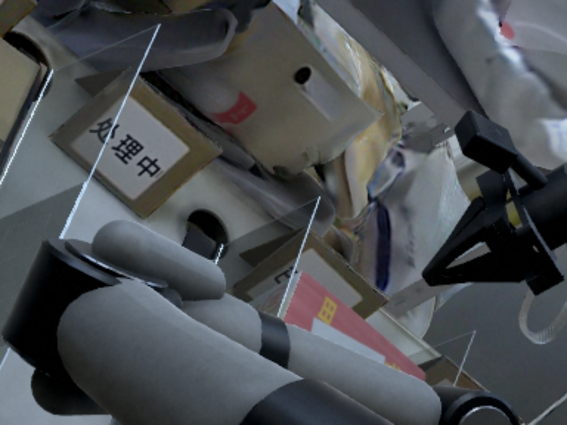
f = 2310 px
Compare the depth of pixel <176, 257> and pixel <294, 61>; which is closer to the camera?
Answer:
pixel <176, 257>
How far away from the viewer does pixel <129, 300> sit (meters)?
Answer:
1.25
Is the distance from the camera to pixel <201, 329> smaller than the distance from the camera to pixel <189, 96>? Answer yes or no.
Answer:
yes
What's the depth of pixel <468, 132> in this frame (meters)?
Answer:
1.79
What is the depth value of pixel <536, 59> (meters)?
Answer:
1.95
